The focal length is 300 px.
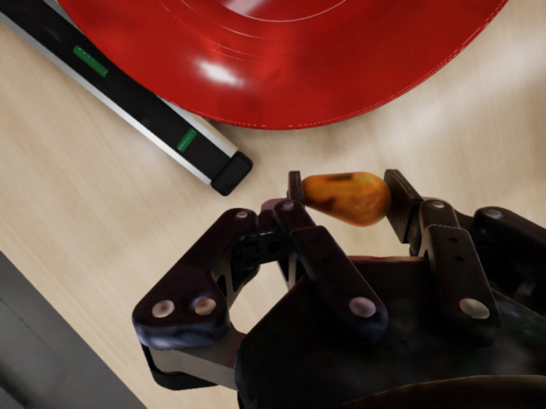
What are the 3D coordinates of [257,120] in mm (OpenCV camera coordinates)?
(-9, -49, 176)

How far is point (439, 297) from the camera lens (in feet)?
0.25

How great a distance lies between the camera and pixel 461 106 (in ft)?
0.64

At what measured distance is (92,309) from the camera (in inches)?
11.11

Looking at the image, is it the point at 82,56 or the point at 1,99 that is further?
the point at 1,99

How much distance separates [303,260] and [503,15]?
194 mm

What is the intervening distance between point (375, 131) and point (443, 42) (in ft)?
0.20

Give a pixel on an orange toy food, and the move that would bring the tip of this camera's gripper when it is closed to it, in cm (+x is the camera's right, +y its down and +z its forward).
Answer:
(327, 197), offset (-1.0, 0.7, -1.6)

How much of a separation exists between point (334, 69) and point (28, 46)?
19.3 centimetres

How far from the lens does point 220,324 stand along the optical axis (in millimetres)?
76

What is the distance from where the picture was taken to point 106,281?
0.27 metres

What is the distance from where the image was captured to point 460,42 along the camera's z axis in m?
0.15

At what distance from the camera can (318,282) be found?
0.261ft

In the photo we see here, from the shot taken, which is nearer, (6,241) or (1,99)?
(1,99)

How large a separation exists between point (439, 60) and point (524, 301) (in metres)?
0.12

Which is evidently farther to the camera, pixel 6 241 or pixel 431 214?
pixel 6 241

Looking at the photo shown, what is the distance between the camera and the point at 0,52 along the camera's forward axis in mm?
195

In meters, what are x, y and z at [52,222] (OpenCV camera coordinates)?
(-0.178, 0.015, 0.246)
